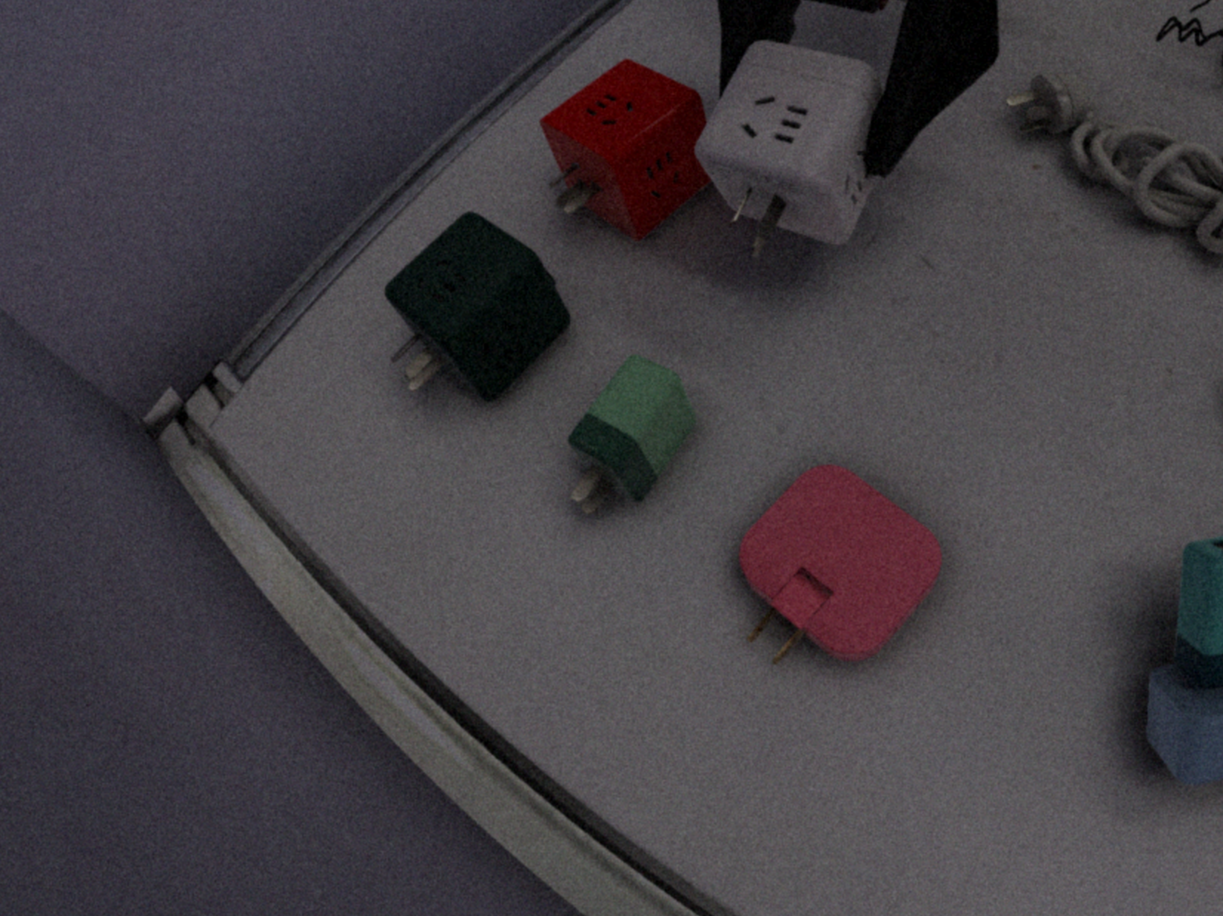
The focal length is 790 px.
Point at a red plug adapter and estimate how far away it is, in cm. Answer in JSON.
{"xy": [600, 132], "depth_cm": 35.8}
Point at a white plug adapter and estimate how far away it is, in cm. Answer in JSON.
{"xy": [763, 148], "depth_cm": 27.9}
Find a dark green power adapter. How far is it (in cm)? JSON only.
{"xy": [508, 304], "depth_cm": 32.8}
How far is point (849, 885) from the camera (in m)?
0.223
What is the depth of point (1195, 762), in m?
0.188
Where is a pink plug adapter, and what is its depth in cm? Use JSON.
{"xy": [860, 603], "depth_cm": 26.3}
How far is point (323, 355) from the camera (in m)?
0.398
